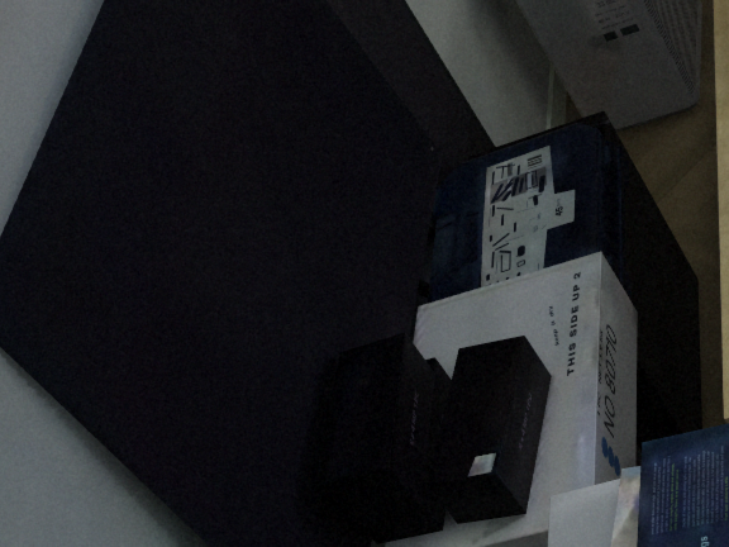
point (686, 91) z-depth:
3.14m
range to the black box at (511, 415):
1.92m
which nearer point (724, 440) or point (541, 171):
point (724, 440)
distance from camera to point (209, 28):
2.04m
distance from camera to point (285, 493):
1.87m
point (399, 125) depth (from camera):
2.39m
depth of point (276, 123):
2.11m
